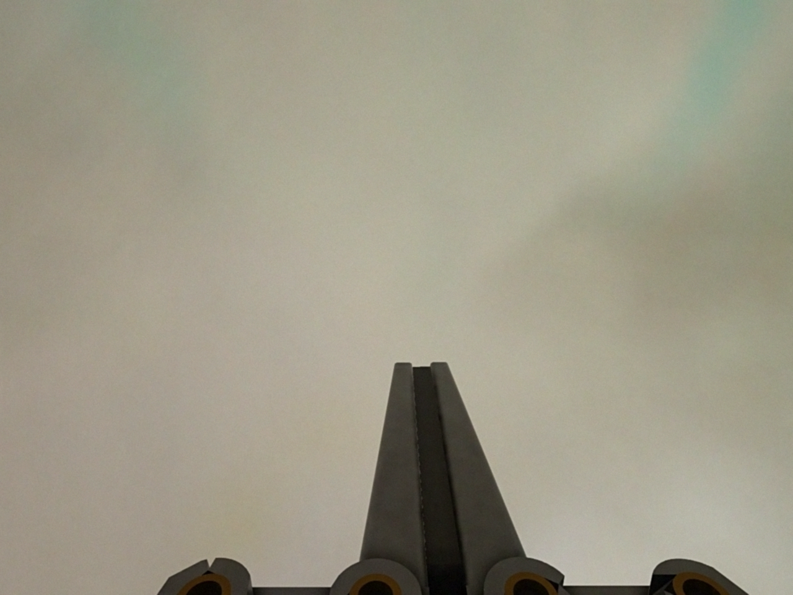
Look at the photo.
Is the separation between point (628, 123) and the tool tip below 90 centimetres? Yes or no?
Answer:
yes
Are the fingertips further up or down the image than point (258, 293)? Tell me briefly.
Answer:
The fingertips are further down in the image.
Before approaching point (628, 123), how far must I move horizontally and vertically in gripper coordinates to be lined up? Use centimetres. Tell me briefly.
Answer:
It's 19.2 centimetres to the right and 8.4 centimetres up.
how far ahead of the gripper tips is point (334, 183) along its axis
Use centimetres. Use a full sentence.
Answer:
The approach-axis offset between the TCP and point (334, 183) is 43.3 centimetres.
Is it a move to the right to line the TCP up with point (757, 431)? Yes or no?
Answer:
yes
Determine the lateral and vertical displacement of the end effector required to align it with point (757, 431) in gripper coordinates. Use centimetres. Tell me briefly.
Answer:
Shift 24.8 centimetres to the right and 12.7 centimetres down.
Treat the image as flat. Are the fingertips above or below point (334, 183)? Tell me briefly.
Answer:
In the image, the fingertips are below point (334, 183).
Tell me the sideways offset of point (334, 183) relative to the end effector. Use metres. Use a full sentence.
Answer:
Taken left-right from the claw, point (334, 183) is located 0.075 metres to the left.
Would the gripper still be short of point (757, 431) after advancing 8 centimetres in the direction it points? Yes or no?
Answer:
yes
